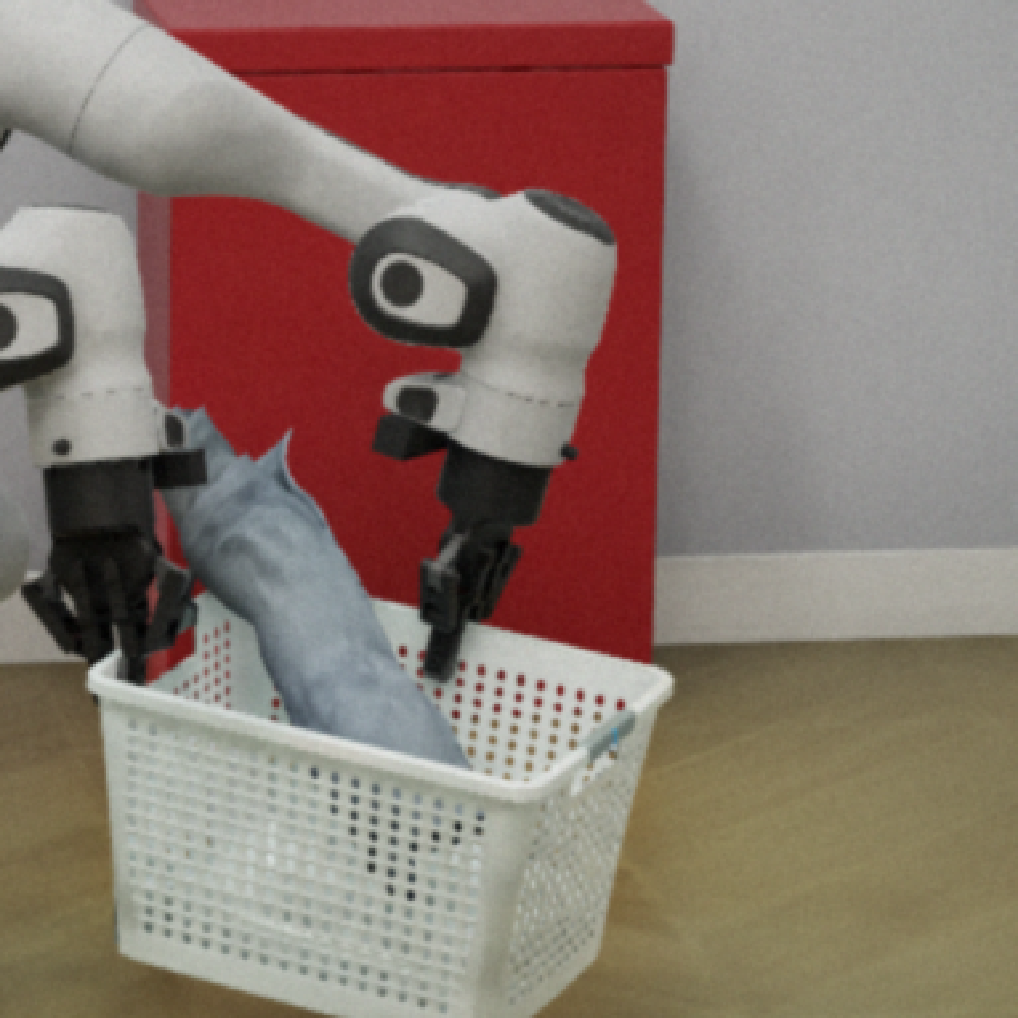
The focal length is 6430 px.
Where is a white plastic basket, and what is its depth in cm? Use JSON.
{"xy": [195, 793], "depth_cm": 456.0}
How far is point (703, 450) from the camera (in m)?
5.711
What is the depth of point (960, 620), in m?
5.770
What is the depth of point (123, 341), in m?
4.398
